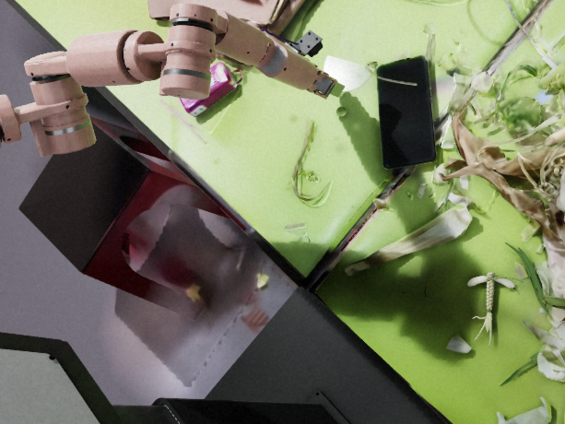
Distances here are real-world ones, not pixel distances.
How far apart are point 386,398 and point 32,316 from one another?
4.683ft

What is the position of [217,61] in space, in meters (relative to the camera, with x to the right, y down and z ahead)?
(-0.116, -0.266, 1.296)

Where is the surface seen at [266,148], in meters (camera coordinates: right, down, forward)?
(-0.026, -0.103, 1.204)

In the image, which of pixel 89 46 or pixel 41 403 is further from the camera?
pixel 89 46

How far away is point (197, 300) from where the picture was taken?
7.038 feet

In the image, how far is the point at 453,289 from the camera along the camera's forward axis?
1015 millimetres

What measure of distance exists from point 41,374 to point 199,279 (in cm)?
133.9

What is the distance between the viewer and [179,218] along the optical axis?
2295 mm

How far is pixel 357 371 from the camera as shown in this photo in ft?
5.152

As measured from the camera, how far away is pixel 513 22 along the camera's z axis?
106.2cm

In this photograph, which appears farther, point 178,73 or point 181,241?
point 181,241

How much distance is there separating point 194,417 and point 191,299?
101.7 centimetres

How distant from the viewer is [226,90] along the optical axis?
1.252m

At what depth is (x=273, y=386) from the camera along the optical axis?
1.650 m

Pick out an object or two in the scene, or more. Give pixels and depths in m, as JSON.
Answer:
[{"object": "black phone", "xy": [402, 147], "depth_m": 1.078}]

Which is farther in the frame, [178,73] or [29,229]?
[29,229]

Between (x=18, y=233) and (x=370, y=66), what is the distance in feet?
6.017

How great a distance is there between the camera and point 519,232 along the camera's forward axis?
0.992m
